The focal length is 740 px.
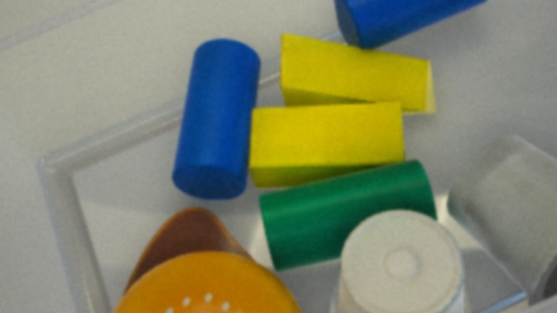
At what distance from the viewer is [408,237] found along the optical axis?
234 millimetres

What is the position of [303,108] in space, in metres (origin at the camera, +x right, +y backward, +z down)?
(0.010, -0.297, -0.019)

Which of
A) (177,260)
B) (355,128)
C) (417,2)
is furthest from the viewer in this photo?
(417,2)

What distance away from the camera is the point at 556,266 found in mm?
233

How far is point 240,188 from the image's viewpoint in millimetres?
289

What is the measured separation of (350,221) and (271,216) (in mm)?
28

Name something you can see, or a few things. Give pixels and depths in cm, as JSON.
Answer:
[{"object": "blue cylinder", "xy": [382, 0], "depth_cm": 30.7}]

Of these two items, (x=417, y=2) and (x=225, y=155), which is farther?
(x=417, y=2)

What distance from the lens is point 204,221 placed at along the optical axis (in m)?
0.28

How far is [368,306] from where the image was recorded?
0.22 meters

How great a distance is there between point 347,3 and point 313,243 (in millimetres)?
106

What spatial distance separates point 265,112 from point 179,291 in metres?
0.09

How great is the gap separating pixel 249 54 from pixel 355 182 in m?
0.08

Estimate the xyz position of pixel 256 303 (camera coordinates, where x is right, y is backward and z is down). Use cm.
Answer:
(-0.7, -24.6, 4.8)

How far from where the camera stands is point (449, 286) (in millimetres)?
225

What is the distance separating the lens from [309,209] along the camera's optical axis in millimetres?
261

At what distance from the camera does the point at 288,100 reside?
30.3 centimetres

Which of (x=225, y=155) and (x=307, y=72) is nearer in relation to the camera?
(x=225, y=155)
